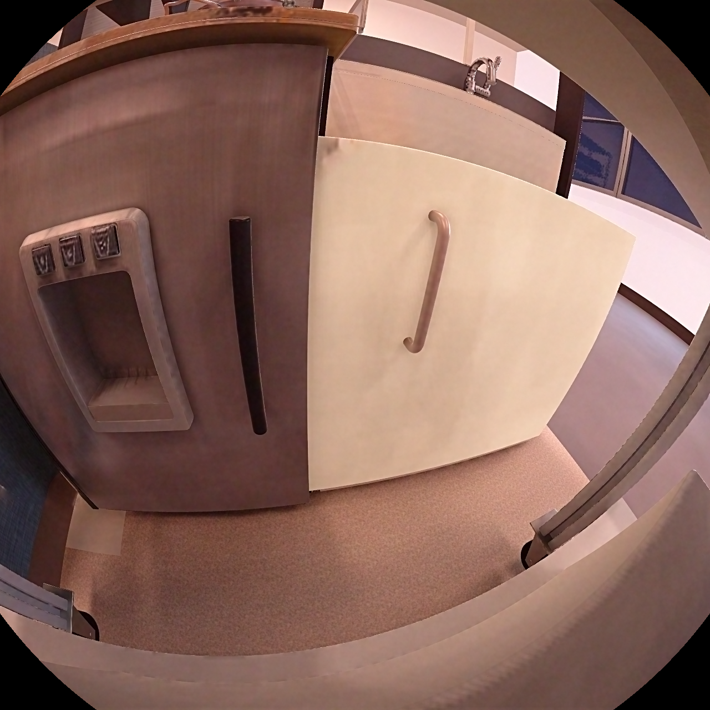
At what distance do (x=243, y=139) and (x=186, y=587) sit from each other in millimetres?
467

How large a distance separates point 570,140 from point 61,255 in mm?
686

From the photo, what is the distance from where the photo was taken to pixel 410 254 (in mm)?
228

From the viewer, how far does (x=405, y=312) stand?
0.26 metres

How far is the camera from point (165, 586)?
25.6cm

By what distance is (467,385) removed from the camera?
0.34 m

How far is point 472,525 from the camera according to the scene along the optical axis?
388mm

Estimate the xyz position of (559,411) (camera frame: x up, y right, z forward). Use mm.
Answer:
(-140, 502, 618)

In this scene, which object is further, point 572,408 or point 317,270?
point 572,408

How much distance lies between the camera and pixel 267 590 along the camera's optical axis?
28.8 centimetres

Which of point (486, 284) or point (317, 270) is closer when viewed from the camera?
point (317, 270)

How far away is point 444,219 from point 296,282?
11.5cm

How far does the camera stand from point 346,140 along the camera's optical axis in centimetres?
16.5

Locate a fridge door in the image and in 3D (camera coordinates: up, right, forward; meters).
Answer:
[196,252], at (0.065, -0.101, 0.166)

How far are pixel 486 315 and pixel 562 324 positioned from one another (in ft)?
0.48

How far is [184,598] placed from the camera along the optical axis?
0.825ft

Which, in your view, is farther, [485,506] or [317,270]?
[485,506]

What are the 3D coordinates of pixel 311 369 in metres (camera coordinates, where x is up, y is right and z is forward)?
(-0.013, -0.039, 0.269)
